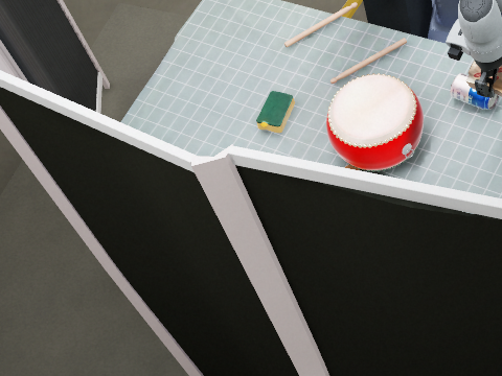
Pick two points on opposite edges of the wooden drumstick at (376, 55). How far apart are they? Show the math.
Physical span ≈ 23.5 cm
Opposite edges: (330, 82), (406, 39)
Span in pixels = √((406 − 330)² + (82 − 39)²) = 87 px
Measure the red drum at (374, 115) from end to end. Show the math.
Physical span ≈ 24.2 cm
Opposite edges: (374, 74), (374, 171)
Span in pixels = 171 − 74 = 97 px
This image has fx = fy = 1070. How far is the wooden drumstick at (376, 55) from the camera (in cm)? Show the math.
Distance = focal length × physical span / span in pixels = 1070 × 23.5 / 87 = 289.0 cm
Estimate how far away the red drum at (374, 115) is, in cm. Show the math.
Distance = focal length × physical span / span in pixels = 1070 × 24.2 / 97 = 266.9 cm
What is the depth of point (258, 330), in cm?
203.3
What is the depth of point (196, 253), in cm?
186.9
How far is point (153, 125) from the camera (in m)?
2.878
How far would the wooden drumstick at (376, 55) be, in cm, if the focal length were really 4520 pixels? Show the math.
Distance = focal length × physical span / span in pixels = 4520 × 23.5 / 87 = 1220.9 cm
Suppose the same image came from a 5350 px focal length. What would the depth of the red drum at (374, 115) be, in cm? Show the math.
Distance = focal length × physical span / span in pixels = 5350 × 24.2 / 97 = 1334.7 cm
